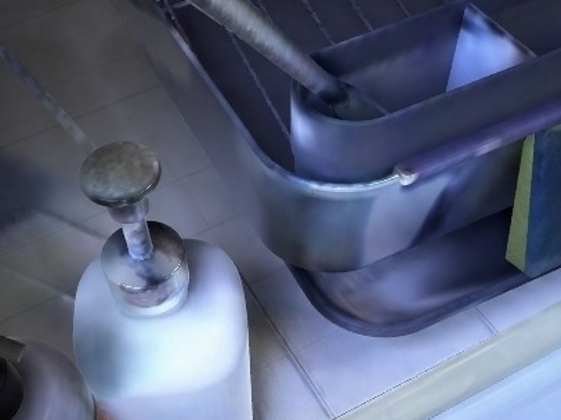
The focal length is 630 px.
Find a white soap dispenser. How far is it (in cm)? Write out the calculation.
Location: (177, 408)
Edges: (78, 370), (248, 356)
Size in pixels = sqrt((248 - 78)^2 + (370 - 356)^2) = 171 px
Real size: about 6.3 cm
Depth = focal length * real size / size in pixels = 630 * 6.3 / 171 = 23.2 cm
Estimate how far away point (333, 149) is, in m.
0.259
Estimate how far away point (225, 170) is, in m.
0.355
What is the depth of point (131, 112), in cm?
49.6
